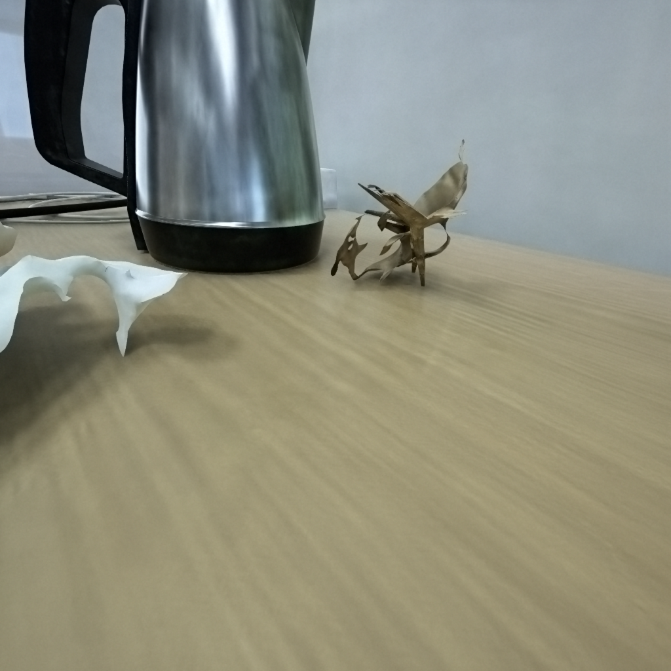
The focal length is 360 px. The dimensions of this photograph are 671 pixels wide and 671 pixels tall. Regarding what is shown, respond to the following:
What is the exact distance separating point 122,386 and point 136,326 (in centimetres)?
5.0

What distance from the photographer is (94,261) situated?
127 mm

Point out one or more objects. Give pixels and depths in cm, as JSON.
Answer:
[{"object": "white crumpled sheet", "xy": [136, 289], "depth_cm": 12.7}, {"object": "white charging cable", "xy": [111, 194], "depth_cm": 52.9}, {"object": "crumpled brown scrap", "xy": [443, 194], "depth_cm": 21.3}]

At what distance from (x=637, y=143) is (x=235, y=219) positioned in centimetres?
42.3

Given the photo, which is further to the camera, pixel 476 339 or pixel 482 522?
pixel 476 339

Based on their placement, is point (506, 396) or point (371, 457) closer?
point (371, 457)

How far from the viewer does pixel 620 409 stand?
0.13 m

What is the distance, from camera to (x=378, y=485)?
0.09 meters

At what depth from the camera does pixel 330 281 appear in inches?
9.49

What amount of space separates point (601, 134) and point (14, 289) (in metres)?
0.52

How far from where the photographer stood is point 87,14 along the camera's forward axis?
8.96 inches

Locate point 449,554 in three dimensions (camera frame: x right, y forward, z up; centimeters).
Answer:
(2.4, 7.6, -4.6)

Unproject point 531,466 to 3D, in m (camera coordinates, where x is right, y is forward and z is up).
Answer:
(0.054, 0.100, -0.036)

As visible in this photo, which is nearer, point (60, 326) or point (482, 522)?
point (482, 522)

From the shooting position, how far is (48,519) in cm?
7.8

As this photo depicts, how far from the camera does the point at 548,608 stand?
68mm

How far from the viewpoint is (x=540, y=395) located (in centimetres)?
13.2

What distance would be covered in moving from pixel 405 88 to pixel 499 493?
625 millimetres
